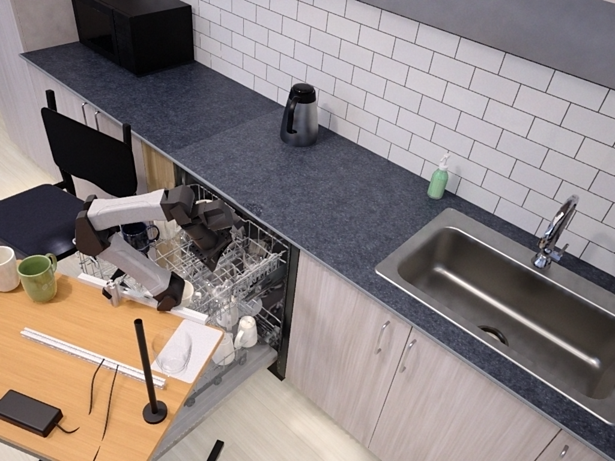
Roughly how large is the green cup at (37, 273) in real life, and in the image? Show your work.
Real size ≈ 12.8 cm
Endpoints: (35, 255), (42, 301)
Size in pixels = sqrt((42 - 35)^2 + (301 - 255)^2) = 47 px
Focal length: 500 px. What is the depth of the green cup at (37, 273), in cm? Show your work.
Distance = focal length * real size / size in pixels = 500 * 12.8 / 47 = 136.2 cm
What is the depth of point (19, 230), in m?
1.89
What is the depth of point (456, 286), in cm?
170.8
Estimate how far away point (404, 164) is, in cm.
190.0
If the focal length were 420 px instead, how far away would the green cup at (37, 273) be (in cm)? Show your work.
Distance = focal length * real size / size in pixels = 420 * 12.8 / 47 = 114.4 cm
